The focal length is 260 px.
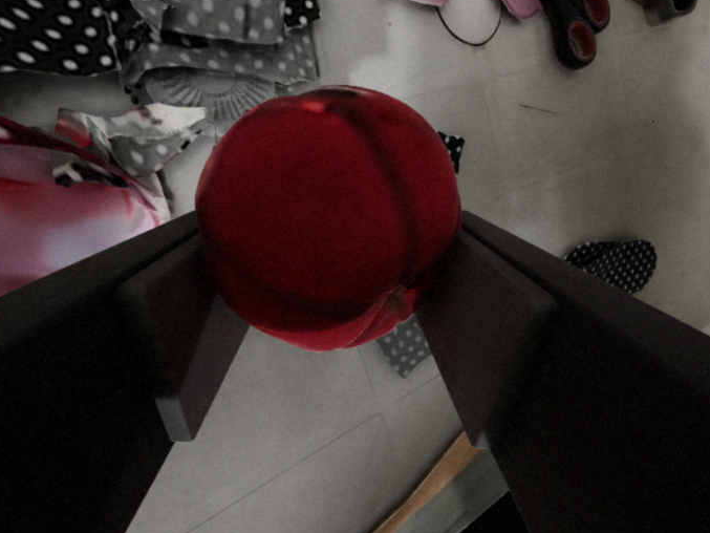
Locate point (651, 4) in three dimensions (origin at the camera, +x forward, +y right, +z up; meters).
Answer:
(0.215, 0.243, 0.218)

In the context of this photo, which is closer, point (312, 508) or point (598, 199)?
point (312, 508)

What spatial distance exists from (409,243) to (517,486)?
34 mm

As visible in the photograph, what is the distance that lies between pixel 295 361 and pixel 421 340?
0.075 meters

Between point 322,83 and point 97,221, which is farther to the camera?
point 322,83

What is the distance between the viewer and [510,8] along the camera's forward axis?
0.538 ft

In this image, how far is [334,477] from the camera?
16.1 cm

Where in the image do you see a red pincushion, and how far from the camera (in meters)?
(320,166), 0.031 meters

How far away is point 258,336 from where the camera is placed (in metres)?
0.135

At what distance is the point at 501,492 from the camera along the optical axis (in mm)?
218

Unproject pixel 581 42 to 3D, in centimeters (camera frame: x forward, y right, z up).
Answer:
(19.3, 16.8, 16.9)

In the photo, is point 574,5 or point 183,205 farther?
point 574,5

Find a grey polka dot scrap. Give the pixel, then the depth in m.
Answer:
(197,5), 0.087 m

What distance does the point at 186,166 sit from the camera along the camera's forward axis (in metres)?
0.113

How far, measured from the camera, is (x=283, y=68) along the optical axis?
11.8 cm

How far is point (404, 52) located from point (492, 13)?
0.078 meters

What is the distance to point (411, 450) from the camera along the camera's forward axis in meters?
0.181

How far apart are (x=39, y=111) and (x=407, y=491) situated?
282 mm

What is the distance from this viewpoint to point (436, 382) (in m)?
0.183
